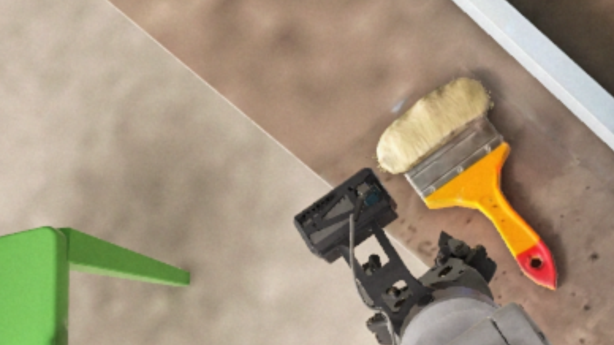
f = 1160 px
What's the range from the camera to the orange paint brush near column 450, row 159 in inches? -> 43.5 inches
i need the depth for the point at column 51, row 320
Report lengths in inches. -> 66.9 inches
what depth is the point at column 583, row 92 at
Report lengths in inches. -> 41.2 inches
